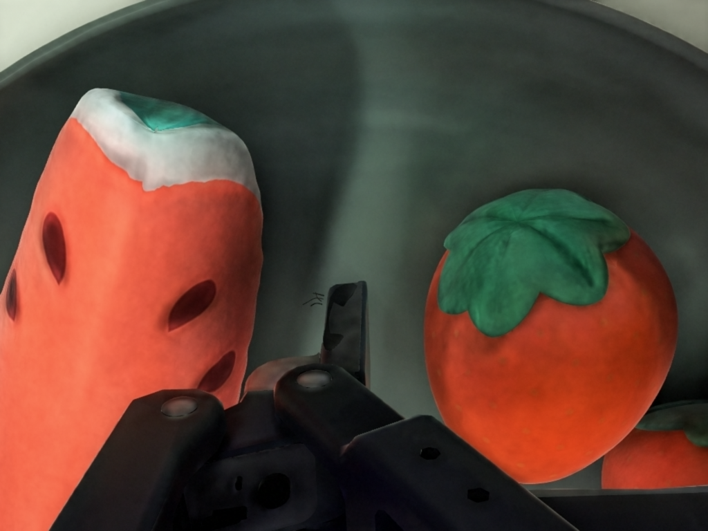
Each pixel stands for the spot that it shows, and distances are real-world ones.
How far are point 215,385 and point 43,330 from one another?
0.033 metres

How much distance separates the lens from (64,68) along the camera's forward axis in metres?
0.151

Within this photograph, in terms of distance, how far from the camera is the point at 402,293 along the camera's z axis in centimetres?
19.0

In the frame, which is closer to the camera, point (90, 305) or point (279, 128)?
point (90, 305)

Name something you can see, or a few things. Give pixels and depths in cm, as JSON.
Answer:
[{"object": "red strawberry", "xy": [529, 345], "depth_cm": 14.2}]

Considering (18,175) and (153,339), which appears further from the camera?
(18,175)

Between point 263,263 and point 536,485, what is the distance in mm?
88

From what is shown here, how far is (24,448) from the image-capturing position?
5.99 inches

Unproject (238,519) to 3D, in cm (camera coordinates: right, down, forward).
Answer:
(-1.5, 3.3, 10.9)

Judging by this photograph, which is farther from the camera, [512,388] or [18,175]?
[18,175]

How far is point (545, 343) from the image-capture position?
14.1 cm

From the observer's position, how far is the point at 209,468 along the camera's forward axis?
111mm

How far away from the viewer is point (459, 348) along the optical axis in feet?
0.500

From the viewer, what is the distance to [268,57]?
6.52 inches

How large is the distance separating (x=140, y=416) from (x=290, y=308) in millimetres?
83

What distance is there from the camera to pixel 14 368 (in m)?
0.152

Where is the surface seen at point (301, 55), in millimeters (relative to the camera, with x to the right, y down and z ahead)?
(-10, -42, 166)
